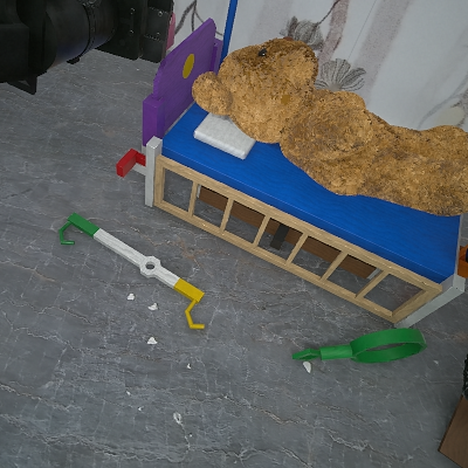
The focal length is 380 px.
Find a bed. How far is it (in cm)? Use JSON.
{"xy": [355, 246], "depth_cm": 42.4}
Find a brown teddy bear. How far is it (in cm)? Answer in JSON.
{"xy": [415, 172], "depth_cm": 38.5}
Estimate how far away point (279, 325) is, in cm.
46.3
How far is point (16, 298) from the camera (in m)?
0.440
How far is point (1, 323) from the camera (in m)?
0.422
